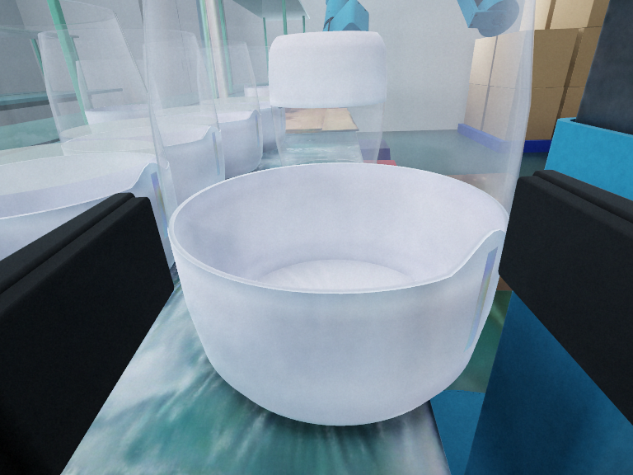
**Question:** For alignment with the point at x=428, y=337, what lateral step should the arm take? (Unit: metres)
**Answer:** My estimate is 0.036 m right.

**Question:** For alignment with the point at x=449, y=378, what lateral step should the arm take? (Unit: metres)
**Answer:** My estimate is 0.054 m right.

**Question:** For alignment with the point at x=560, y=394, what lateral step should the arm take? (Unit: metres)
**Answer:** My estimate is 0.190 m right.

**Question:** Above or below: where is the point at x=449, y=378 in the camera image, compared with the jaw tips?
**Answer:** In the camera image, the point at x=449, y=378 is below the jaw tips.

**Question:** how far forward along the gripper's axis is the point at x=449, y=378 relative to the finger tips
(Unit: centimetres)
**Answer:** 3.9 cm forward.

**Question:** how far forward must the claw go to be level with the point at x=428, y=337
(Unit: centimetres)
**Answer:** 2.8 cm more.

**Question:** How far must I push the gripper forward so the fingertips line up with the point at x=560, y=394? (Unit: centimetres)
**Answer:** It's 12.4 cm.

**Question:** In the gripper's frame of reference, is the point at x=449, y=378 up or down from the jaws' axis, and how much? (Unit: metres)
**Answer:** Move the gripper 0.087 m down.

